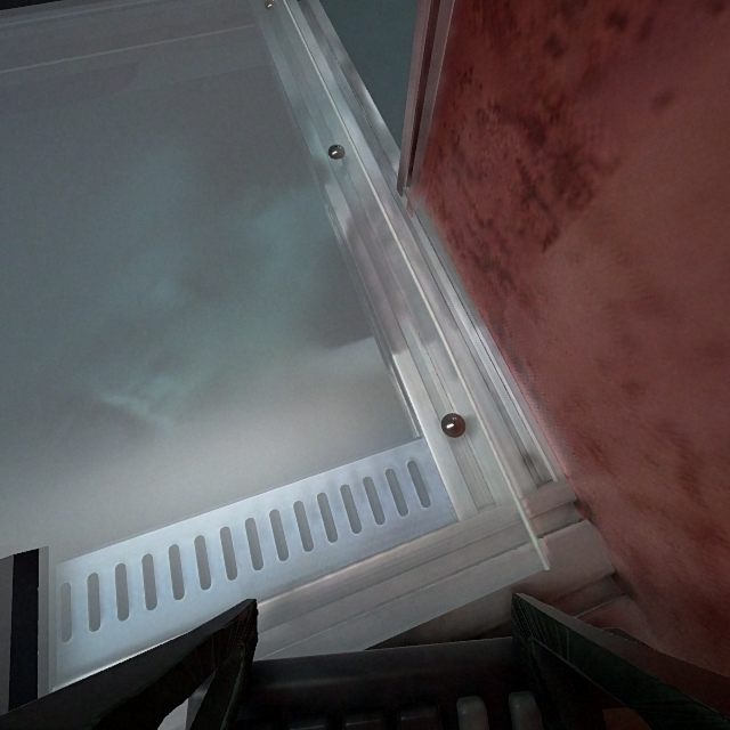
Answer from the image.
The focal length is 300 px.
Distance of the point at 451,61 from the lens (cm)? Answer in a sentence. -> The range from the camera to the point at 451,61 is 12.1 cm.
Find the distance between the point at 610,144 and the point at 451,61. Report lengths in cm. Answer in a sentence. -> The segment joining the point at 610,144 and the point at 451,61 has a length of 8.4 cm.
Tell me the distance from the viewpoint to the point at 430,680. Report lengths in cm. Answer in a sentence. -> The camera depth at the point at 430,680 is 10.0 cm.
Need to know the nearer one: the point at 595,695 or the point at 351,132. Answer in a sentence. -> Of the point at 595,695 and the point at 351,132, the shallower in depth is the point at 595,695.
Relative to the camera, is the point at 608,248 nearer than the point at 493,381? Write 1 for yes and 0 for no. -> 1
